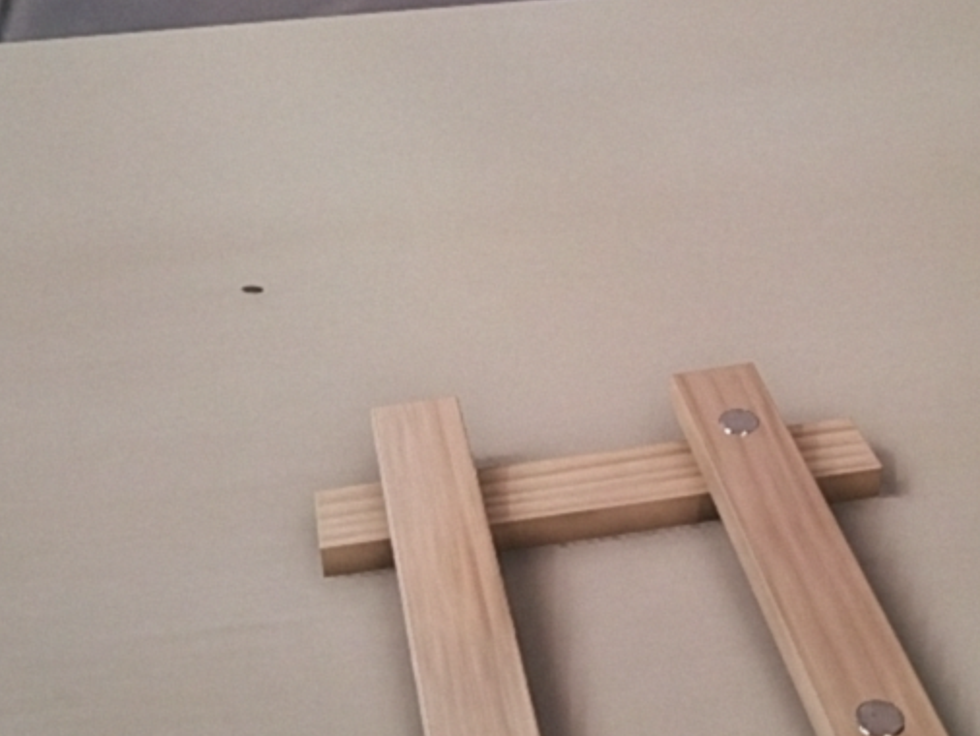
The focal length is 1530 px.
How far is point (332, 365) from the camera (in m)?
0.348
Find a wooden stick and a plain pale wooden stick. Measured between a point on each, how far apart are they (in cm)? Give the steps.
Wooden stick: at (820, 578), depth ≈ 26.2 cm
Plain pale wooden stick: at (446, 564), depth ≈ 26.7 cm
Offset across the image ≈ 6.4 cm
Depth offset = 26.7 - 26.2 = 0.5 cm
Distance = √(offset across the image² + depth offset²) = √(6.4² + 0.5²) = 6.4 cm
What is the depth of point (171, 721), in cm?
25.6
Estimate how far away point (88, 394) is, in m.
0.342
